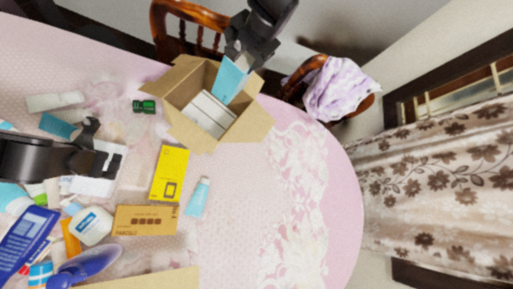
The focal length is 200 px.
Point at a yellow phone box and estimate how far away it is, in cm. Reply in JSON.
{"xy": [167, 174], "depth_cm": 64.4}
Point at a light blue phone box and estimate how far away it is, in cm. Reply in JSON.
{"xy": [232, 86], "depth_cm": 52.9}
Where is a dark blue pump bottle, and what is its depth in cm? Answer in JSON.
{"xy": [104, 255], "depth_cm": 48.1}
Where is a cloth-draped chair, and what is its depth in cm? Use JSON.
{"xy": [322, 98], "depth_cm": 84.0}
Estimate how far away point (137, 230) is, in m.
0.552
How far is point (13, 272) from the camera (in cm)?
49.7
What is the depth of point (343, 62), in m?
0.793
